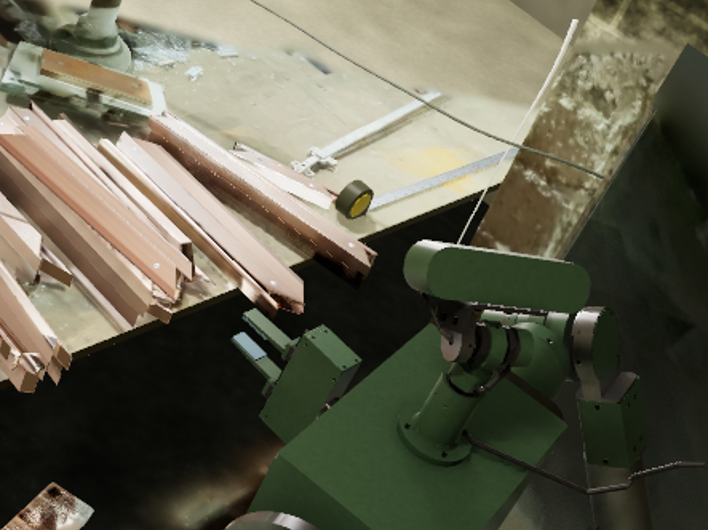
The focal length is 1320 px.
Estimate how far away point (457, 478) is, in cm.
111.7
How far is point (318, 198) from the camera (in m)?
2.151
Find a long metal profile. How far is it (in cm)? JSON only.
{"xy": [10, 299], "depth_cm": 165.4}
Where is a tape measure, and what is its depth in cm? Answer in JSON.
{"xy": [354, 205], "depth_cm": 212.6}
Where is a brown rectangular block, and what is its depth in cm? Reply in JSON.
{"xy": [136, 90], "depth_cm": 217.2}
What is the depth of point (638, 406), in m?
1.483
